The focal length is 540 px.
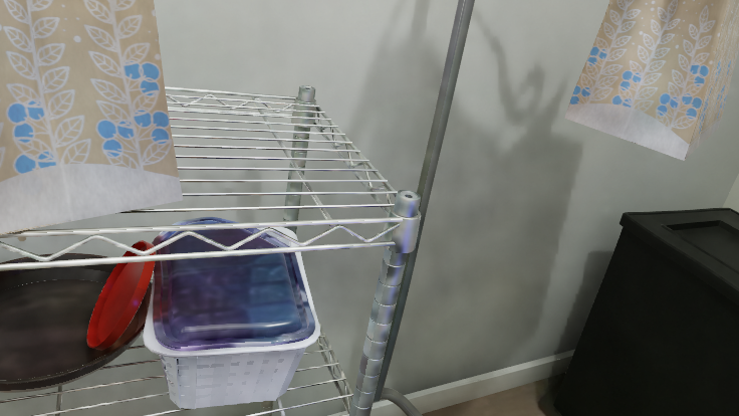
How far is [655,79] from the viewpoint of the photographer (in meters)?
0.69

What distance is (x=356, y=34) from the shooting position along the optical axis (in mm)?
993

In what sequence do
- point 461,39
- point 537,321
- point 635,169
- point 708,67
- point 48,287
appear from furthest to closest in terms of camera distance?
point 537,321
point 635,169
point 461,39
point 48,287
point 708,67

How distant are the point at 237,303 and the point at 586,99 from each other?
54.0 cm

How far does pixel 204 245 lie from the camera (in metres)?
0.77

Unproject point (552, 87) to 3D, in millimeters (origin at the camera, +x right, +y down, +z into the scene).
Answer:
(439, -287, 1252)

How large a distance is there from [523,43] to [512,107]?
14.6 centimetres

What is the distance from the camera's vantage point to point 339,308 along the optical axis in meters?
1.30

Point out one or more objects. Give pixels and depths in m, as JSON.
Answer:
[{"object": "red lid", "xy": [116, 317], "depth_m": 0.714}, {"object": "white plastic basket", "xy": [272, 378], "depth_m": 0.675}]

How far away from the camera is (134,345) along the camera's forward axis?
1113 mm

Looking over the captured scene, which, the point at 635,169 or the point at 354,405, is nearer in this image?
the point at 354,405

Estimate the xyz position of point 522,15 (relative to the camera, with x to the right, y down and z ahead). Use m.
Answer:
(0.328, -0.412, 1.121)

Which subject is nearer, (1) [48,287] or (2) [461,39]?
(1) [48,287]

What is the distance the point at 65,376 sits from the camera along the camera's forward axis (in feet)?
2.14

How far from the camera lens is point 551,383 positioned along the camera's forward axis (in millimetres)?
1810

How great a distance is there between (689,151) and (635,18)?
19.2 centimetres

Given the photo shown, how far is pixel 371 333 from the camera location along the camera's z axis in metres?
0.61

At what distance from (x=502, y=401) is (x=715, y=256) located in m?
0.79
